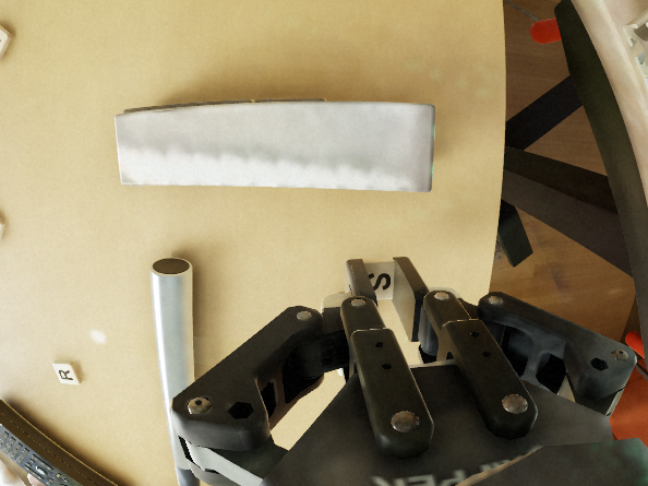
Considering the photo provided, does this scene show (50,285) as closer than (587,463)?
No

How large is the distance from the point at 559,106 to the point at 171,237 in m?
0.772

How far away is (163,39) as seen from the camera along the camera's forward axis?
0.511 ft

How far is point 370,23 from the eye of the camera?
0.160 metres

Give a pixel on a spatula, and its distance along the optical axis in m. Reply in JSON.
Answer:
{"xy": [179, 288], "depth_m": 0.179}

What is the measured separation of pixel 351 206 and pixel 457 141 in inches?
2.52

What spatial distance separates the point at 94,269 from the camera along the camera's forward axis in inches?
7.69

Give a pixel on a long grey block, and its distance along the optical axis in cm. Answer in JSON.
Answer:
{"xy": [289, 132], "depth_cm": 12.6}

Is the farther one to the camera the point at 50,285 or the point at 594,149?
the point at 594,149

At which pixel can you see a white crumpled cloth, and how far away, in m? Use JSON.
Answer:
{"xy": [6, 483], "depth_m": 0.253}

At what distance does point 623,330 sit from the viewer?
1.201 m

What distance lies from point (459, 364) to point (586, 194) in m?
0.422

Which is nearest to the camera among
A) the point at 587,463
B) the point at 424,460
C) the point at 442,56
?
the point at 587,463

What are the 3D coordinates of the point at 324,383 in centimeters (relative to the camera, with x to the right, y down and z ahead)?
(0.1, 8.9, 23.1)

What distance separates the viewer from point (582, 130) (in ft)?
3.004

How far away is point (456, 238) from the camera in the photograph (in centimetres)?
20.1

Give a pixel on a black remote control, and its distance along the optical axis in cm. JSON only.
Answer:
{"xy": [83, 481], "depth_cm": 24.0}

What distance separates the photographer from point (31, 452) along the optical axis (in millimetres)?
223

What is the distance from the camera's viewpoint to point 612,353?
0.284 feet

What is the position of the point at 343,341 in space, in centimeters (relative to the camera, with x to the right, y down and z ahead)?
(0.6, 3.1, 12.0)

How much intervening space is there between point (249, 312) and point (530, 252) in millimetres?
902
